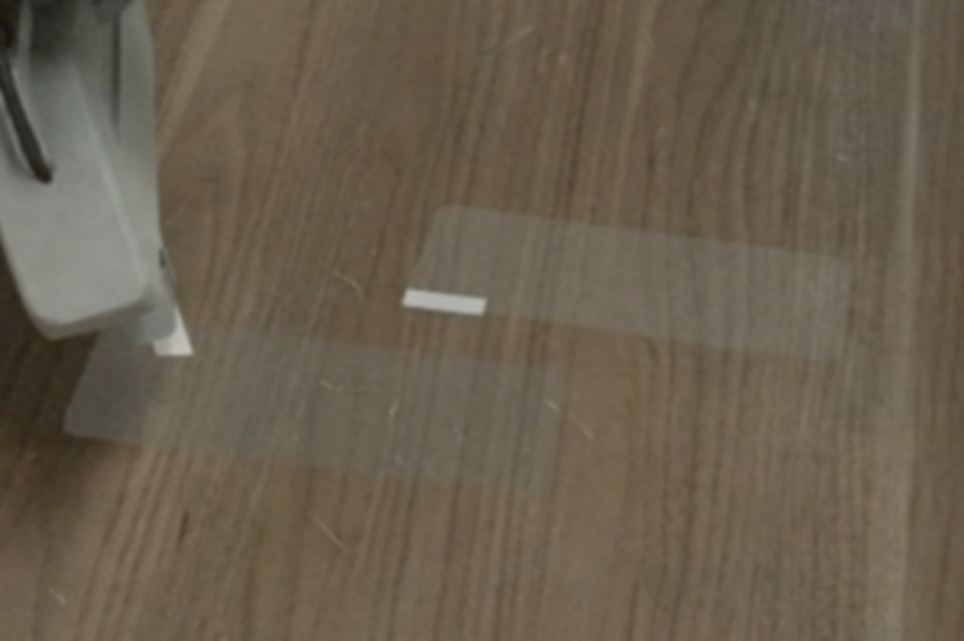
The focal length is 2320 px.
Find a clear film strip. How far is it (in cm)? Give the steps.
Position in the image: (416, 436)
Endpoints: (85, 364), (560, 432)
Apparent size = √((560 − 85)² + (432 − 364)²) = 480 px
Real size ≈ 15.2 cm
Depth = focal length × real size / apparent size = 2320 × 15.2 / 480 = 73.5 cm
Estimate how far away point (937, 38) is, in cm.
93.7
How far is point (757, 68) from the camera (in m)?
0.924
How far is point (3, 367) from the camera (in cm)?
79.8
